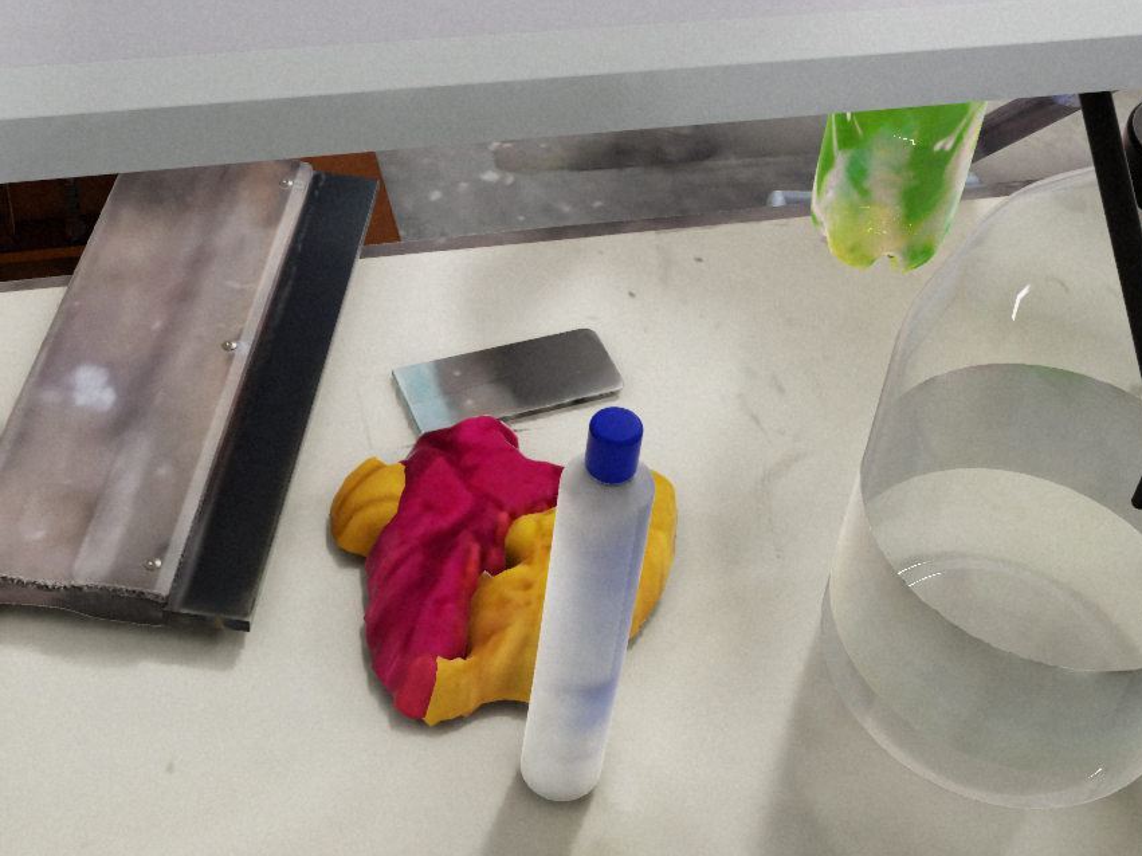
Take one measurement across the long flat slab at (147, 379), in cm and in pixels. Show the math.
Real size: about 12.6 cm
Endpoints: (40, 348), (309, 426)
Size in pixels = sqrt((309 - 40)^2 + (426 - 348)^2) = 280 px
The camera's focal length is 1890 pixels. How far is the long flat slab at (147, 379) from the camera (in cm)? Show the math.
Depth = focal length * real size / size in pixels = 1890 * 12.6 / 280 = 85.0 cm
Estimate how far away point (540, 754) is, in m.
0.719
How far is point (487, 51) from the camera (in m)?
0.341
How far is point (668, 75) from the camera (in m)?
0.345
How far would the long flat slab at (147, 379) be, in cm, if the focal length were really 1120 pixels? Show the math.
Depth = focal length * real size / size in pixels = 1120 * 12.6 / 280 = 50.4 cm
